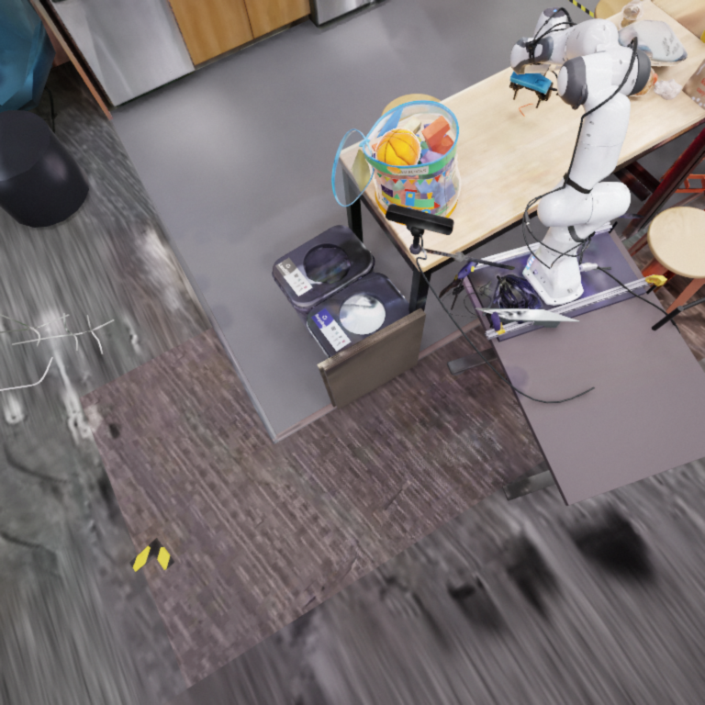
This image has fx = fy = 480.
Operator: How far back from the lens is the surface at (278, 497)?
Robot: 2.33 meters.
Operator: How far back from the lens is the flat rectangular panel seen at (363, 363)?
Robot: 2.08 meters.
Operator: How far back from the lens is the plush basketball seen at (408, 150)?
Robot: 1.43 meters.
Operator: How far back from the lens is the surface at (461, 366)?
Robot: 2.39 meters.
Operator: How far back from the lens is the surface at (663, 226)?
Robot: 2.02 meters.
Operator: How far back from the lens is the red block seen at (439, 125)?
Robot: 1.45 meters.
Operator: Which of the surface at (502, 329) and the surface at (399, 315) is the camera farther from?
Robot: The surface at (399, 315).
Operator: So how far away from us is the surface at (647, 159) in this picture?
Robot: 2.92 meters.
